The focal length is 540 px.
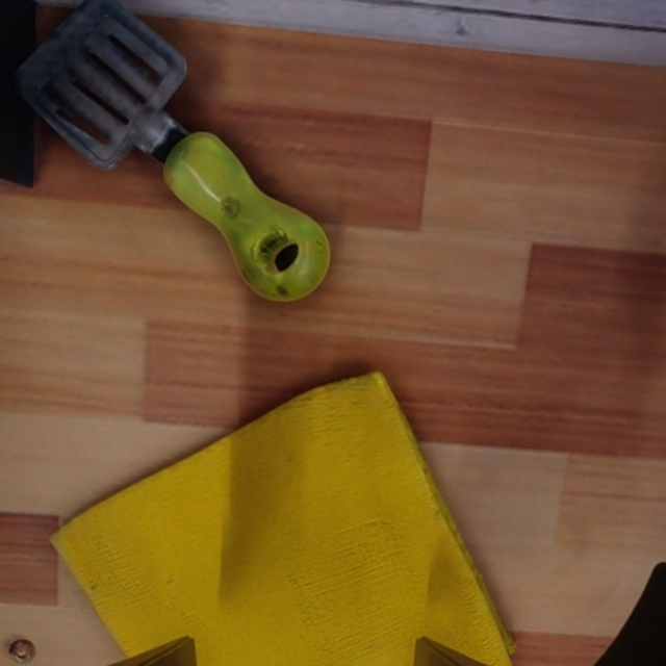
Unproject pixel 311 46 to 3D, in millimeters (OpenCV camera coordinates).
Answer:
(-5, -74, 140)

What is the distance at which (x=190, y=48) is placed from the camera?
13.9 cm

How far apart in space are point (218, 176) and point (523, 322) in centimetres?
9.1

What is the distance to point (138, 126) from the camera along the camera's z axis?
127mm

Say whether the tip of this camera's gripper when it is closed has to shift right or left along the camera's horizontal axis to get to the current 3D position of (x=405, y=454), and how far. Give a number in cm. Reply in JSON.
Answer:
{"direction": "right", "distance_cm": 2.7}

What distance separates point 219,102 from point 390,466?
0.108m

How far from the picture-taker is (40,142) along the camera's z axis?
0.465ft

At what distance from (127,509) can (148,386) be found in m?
0.035

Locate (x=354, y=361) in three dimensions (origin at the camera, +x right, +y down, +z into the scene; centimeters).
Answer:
(0.6, 0.8, 15.3)

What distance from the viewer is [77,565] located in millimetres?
156

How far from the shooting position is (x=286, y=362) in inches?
6.02

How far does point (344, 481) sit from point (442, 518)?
0.030 metres

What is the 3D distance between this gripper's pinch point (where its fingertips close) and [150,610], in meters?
0.049

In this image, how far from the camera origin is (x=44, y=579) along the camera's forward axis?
6.37 inches

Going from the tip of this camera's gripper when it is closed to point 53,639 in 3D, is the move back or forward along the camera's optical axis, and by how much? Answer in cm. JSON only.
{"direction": "forward", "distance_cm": 2.2}

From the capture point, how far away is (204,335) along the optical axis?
15.1 centimetres

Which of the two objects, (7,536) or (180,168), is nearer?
(180,168)

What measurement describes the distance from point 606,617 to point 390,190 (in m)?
0.146

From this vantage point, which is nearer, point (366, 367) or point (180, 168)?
point (180, 168)

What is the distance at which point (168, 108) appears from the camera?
0.141m

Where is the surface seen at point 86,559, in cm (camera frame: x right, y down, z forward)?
(-7.1, 6.5, 15.6)

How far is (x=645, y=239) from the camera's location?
0.150 metres

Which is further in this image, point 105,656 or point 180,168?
point 105,656

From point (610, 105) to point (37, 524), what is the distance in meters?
0.198

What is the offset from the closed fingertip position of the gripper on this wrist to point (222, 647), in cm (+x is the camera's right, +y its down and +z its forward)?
(-2.6, 1.0, 1.8)
